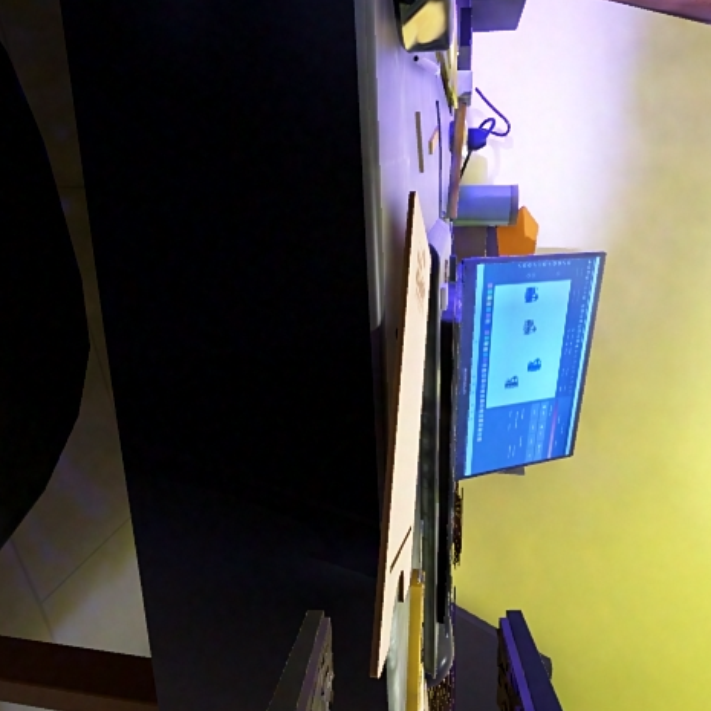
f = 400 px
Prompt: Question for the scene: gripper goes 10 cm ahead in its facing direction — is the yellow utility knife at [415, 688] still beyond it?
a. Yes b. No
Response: a. Yes

